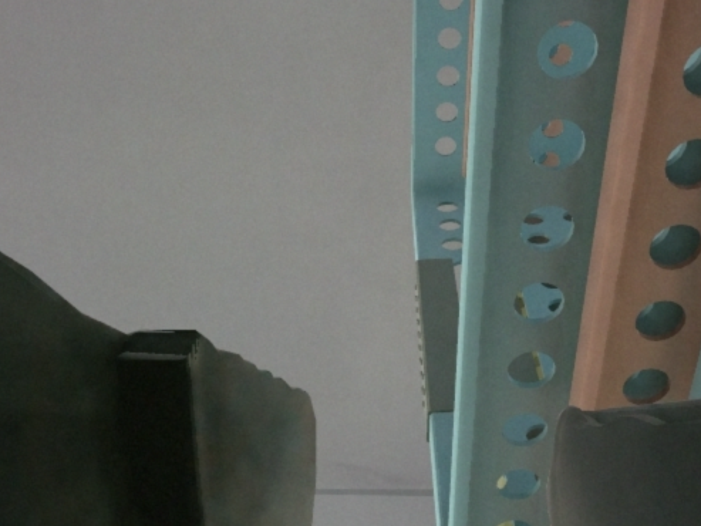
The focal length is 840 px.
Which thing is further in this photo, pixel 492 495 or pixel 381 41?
pixel 381 41

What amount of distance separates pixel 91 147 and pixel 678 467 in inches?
22.74

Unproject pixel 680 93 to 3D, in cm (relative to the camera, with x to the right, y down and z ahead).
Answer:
(4.8, -2.5, 12.2)

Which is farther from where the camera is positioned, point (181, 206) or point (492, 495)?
point (181, 206)

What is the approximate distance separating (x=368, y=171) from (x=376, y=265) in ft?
0.279

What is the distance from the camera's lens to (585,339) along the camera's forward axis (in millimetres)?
142

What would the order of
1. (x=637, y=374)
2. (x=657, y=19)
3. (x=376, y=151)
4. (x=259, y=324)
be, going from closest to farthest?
(x=657, y=19), (x=637, y=374), (x=376, y=151), (x=259, y=324)

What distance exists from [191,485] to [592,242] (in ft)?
0.390

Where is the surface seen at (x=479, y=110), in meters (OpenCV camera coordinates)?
(0.019, -0.022, 0.121)

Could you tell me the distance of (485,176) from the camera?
0.126 m

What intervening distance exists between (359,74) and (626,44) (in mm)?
446

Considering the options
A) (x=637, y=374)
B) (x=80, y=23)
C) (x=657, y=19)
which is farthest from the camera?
(x=80, y=23)

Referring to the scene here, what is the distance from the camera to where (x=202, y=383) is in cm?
3.0

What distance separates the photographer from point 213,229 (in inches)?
24.81

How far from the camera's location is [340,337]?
69.7cm

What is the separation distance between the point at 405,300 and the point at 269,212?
13.4cm

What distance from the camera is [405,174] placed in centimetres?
59.9

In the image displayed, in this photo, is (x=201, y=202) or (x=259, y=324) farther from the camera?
(x=259, y=324)

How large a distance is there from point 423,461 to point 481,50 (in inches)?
28.06

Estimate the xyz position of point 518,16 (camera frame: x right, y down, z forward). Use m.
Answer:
(0.024, -0.035, 0.119)

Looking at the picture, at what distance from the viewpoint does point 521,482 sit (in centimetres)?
21.3

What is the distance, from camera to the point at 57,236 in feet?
2.086

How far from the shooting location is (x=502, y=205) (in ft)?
0.442
